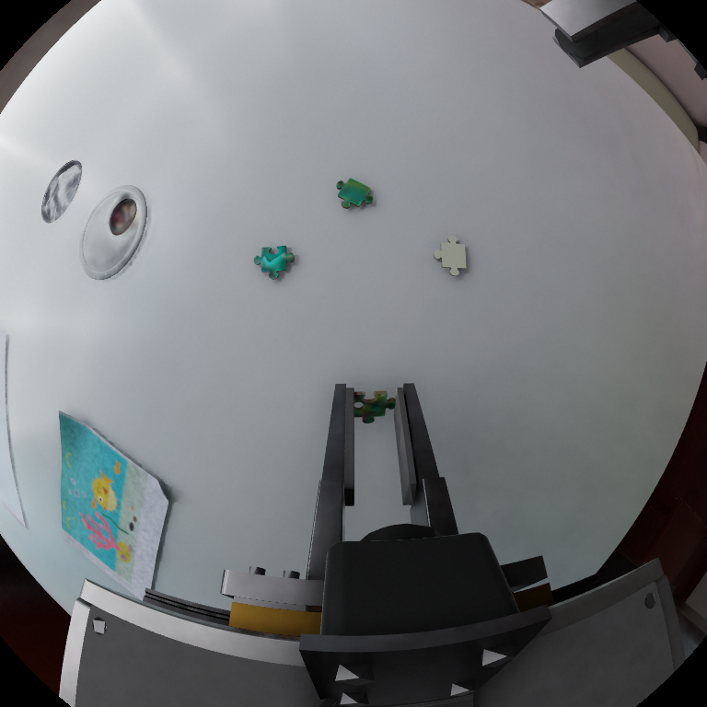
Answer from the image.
**Question:** I'd like the distance from the camera to the round disc at (114, 226). Round it. Reply in plain English.
**Answer:** About 0.16 meters.

**Question:** For this image, determine the depth of the printed cartoon picture sheet at (106, 503). Round it. Reply in plain English.
**Answer:** Around 0.16 meters.

**Question:** What's the camera's distance to the point at (341, 596)? Round it. Reply in plain English.
**Answer:** Depth: 0.03 meters.

